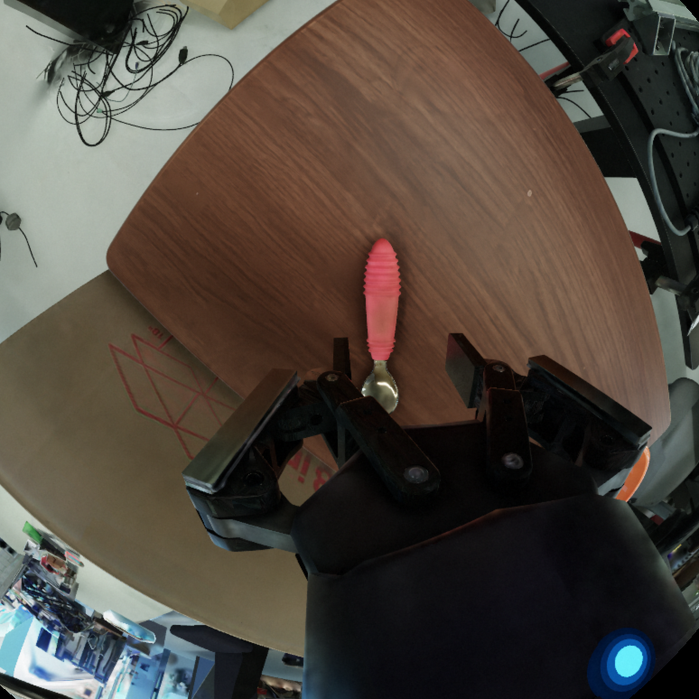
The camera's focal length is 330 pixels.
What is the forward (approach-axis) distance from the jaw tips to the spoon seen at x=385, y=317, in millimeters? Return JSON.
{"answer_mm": 47}
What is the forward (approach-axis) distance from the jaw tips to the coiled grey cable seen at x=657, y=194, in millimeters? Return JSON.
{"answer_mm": 56}
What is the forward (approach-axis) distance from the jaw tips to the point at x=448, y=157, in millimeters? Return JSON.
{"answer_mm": 62}
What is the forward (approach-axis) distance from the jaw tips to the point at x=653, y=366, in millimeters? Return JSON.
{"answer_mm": 58}
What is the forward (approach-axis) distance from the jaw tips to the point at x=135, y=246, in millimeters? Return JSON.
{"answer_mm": 64}
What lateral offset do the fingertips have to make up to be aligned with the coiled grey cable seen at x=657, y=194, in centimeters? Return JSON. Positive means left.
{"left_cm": -25.3}
